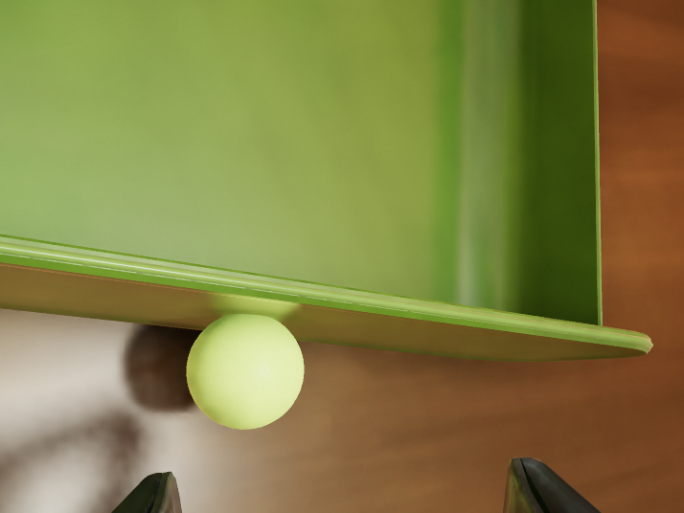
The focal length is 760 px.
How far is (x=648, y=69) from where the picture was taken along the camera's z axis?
0.971 ft

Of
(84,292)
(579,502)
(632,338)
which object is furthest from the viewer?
(632,338)

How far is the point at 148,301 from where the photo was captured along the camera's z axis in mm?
146

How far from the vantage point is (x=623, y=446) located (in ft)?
0.843

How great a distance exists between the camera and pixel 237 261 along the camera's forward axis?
0.194 metres

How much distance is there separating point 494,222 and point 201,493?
4.63 inches

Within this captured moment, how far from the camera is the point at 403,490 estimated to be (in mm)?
211

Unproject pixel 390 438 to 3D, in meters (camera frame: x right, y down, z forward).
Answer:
(0.013, 0.051, 0.211)

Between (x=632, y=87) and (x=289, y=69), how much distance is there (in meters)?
0.148

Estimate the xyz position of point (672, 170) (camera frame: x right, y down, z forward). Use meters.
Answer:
(0.128, -0.033, 0.294)

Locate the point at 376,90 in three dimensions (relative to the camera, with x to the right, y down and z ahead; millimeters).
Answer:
(10, -49, 225)

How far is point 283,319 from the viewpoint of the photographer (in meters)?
0.162

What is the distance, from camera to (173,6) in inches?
7.73

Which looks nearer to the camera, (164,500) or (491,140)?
(164,500)

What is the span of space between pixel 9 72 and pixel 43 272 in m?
0.074

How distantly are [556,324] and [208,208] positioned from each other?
89 mm

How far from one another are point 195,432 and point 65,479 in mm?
31

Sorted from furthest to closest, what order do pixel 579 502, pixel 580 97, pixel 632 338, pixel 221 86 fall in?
pixel 580 97 → pixel 221 86 → pixel 632 338 → pixel 579 502

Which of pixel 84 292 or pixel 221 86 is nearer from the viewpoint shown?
pixel 84 292

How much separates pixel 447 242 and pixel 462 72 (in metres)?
0.057

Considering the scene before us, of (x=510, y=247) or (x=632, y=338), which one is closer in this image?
(x=632, y=338)

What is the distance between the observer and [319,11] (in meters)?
0.219

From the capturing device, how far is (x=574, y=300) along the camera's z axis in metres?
0.211
